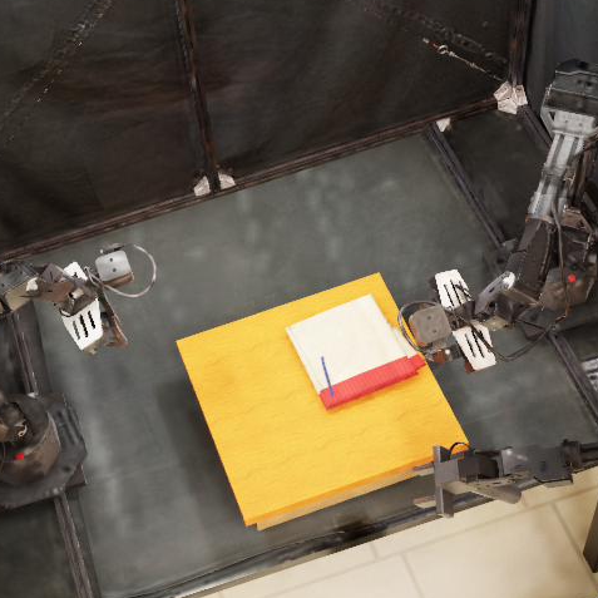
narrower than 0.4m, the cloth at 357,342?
yep
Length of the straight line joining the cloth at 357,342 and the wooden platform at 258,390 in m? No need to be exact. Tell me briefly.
I get 0.2m.
